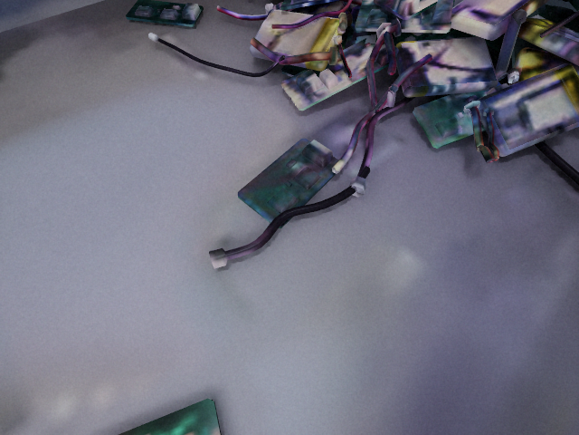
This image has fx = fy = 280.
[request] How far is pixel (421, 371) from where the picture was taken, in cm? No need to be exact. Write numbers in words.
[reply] Six centimetres
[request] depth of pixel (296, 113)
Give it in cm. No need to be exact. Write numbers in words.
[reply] Eleven centimetres
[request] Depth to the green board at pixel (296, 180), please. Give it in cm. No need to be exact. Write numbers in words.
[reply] Nine centimetres
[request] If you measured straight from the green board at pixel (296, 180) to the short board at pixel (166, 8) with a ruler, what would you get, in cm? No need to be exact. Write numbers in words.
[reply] Twelve centimetres
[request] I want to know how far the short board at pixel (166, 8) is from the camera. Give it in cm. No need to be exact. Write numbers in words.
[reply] Thirteen centimetres
